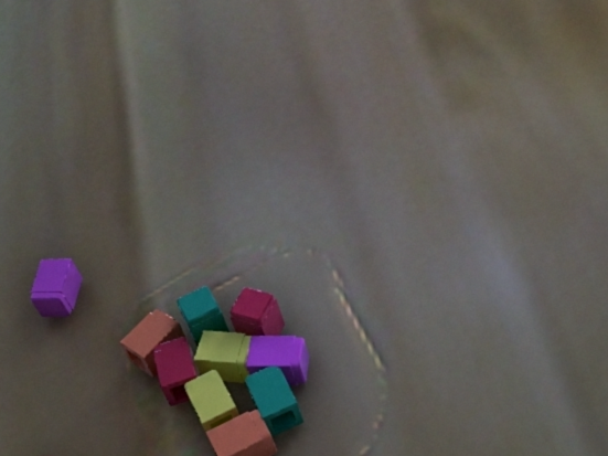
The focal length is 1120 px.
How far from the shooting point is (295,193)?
27.4 centimetres

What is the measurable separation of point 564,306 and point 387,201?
0.168 ft

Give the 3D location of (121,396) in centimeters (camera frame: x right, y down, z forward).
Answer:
(-4.0, 3.7, 24.4)

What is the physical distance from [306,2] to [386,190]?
0.079 m

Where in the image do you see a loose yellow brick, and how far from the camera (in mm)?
(230, 360), 235 mm

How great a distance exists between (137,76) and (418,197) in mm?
94

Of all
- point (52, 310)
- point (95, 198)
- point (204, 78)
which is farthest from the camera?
point (204, 78)

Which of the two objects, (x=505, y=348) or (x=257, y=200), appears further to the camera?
(x=257, y=200)

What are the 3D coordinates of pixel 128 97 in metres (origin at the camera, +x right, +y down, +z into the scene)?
(-0.048, -0.036, 0.309)

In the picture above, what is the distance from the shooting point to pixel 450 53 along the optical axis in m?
0.297

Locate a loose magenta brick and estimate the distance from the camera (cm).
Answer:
[259,359], 23.4 cm

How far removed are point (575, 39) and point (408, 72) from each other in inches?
1.72

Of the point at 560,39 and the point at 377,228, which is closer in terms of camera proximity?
the point at 377,228

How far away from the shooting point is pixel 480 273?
248mm

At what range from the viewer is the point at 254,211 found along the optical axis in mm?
273

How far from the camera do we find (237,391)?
24.0 cm

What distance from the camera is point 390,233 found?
26.1cm

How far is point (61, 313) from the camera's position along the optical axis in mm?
260

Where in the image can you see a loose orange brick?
(254, 436)

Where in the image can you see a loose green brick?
(272, 388)

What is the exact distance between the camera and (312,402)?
23.4 centimetres

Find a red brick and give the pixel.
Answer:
[172,380]
